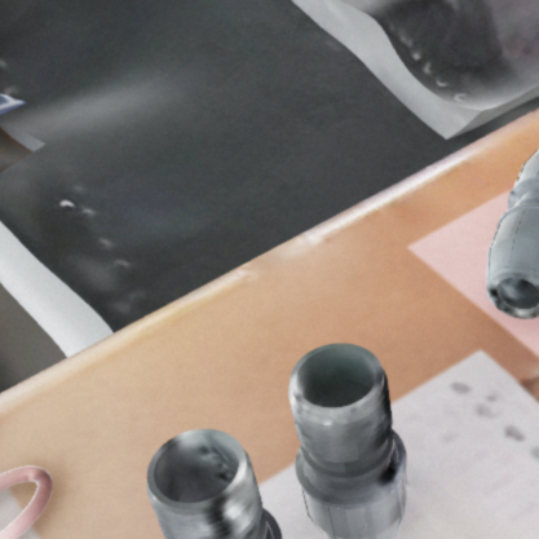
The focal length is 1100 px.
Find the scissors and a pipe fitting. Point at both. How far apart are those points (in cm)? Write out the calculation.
Scissors: at (43, 482), depth: about 51.1 cm
Pipe fitting: at (349, 398), depth: about 44.6 cm
Gap across the image: about 15.1 cm
Depth gap = 51.1 - 44.6 = 6.5 cm
Distance = sqrt(gap across the image^2 + depth gap^2) = sqrt(15.1^2 + 6.5^2) = 16.4 cm
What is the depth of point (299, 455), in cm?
46.1
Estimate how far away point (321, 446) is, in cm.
42.4
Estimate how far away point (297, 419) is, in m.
0.423
